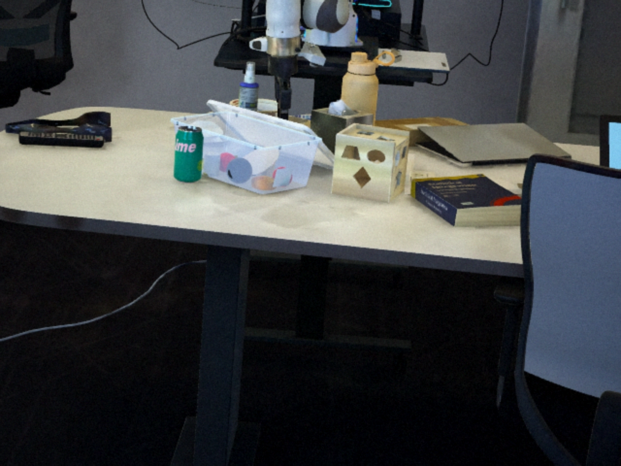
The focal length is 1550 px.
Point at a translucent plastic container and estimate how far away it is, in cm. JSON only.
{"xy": [226, 107], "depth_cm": 372.9}
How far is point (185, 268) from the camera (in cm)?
534.9
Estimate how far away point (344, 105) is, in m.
3.77
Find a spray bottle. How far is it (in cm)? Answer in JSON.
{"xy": [246, 89], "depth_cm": 397.6}
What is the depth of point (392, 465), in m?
3.94
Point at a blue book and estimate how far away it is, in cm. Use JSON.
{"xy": [490, 204], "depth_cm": 338.5}
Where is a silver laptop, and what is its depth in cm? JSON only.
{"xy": [519, 138], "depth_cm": 408.2}
